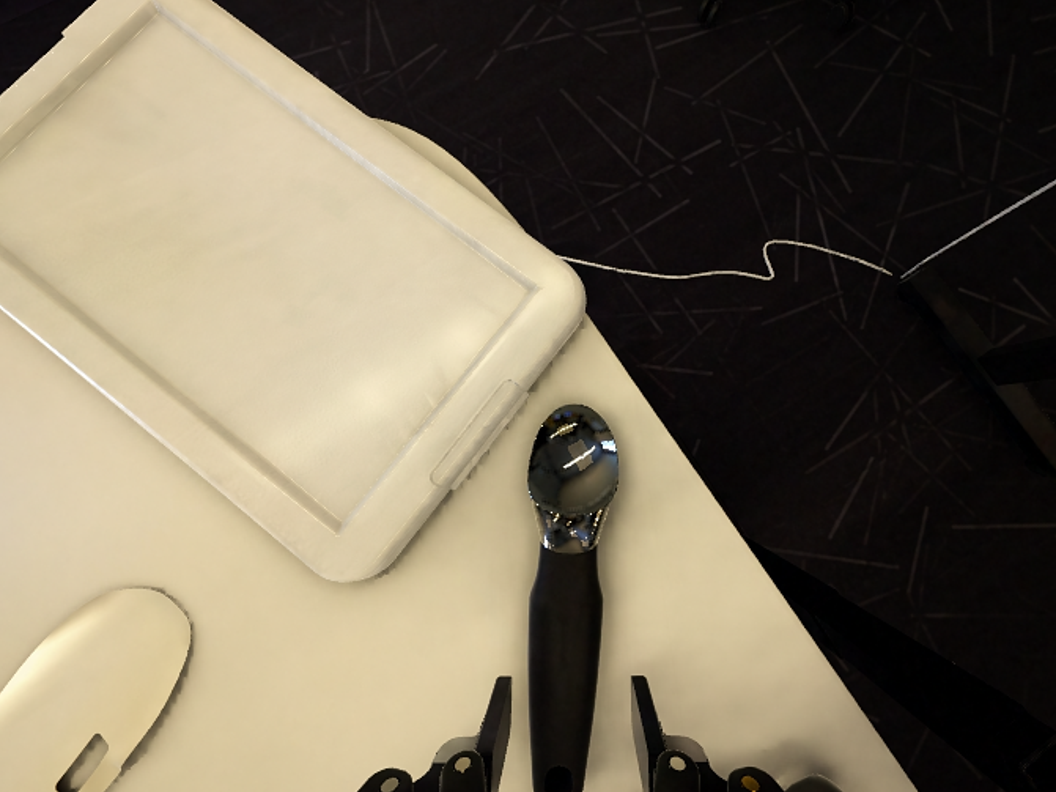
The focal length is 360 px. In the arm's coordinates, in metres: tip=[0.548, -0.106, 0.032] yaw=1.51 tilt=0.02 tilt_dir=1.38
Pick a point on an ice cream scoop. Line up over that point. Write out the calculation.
Ice cream scoop: at (568, 621)
Spot straight below the gripper: (572, 679)
Error right in the picture ≈ -0.002 m
Error up in the picture ≈ 0.025 m
Picture right, in the arm's axes = (cos(yaw), sin(yaw)) = (cos(1.51), sin(1.51)) = (0.061, 0.998)
Picture up, in the arm's axes = (-sin(yaw), cos(yaw)) = (-0.998, 0.061)
Move = error right * picture right + error up * picture up = -0.002 * (0.061, 0.998) + 0.025 * (-0.998, 0.061) = (-0.025, 0.000) m
Target = tip + move = (0.548, -0.106) + (-0.025, 0.000) = (0.523, -0.106) m
Distance to move = sqrt((-0.025)^2 + 0.000^2) = 0.025 m
Already lined up (within 0.02 m)? 0.025 >= 0.02, so no
